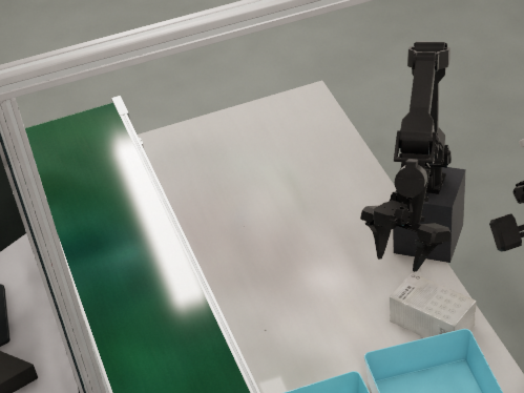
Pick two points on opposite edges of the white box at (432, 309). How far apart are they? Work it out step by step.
Real size: about 12.3 cm
Edge pixels: (421, 336), (442, 285)
Size in the image = sqrt((442 - 421)^2 + (336 - 285)^2) = 55 px
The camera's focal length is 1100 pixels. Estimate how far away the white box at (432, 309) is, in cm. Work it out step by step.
Distance from the camera = focal length * real size / size in the image = 1100 * 12.3 / 55 = 246.0 cm
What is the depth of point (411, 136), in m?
2.113
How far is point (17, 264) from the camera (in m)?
2.958
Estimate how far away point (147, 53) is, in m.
1.714
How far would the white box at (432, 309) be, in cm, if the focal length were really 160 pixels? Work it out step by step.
Distance from the camera = focal length * real size / size in the image = 160 * 12.3 / 55 = 35.8 cm
